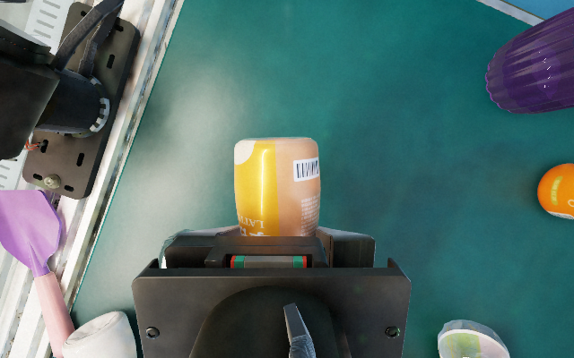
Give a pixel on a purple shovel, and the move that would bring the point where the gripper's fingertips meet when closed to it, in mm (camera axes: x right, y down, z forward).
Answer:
[26,234], offset (-284, 20, 87)

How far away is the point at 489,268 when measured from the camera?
0.30 m

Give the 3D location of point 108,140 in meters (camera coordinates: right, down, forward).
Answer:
(-0.200, -0.043, 0.284)

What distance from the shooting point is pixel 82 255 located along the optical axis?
30.3 centimetres

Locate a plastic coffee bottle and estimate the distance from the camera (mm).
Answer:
[288, 168], 143 mm

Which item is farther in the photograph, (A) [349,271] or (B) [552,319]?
(B) [552,319]

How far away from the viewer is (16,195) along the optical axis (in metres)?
0.28

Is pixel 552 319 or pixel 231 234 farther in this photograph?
pixel 552 319

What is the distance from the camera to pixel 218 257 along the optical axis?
97mm

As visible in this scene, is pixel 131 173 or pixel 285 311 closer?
pixel 285 311

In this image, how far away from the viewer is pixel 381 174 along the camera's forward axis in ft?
0.94

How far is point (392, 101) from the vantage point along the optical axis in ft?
0.92

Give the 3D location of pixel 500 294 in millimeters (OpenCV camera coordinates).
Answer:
(255, 139, 302)

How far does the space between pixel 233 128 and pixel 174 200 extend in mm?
107

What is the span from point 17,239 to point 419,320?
18.57 inches

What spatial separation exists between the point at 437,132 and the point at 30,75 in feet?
1.16

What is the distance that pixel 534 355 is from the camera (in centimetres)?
30.9

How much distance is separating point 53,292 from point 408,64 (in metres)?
0.47

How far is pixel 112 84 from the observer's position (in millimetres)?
267
